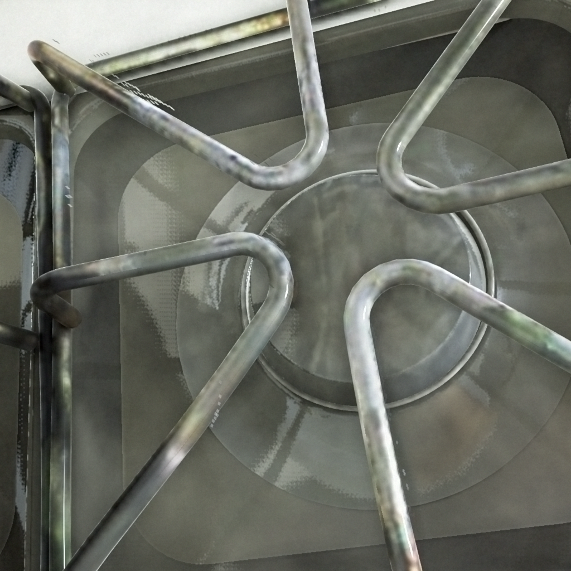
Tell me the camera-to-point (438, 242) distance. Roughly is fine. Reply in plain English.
Measured from the camera, point (438, 242) is 23 cm away.
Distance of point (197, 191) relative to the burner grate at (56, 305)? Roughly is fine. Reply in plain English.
Straight-line distance, the burner grate at (56, 305) to point (197, 191): 8 cm.
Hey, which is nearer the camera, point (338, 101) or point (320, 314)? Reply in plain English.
Between point (338, 101) and point (320, 314), the one more in the foreground is point (320, 314).
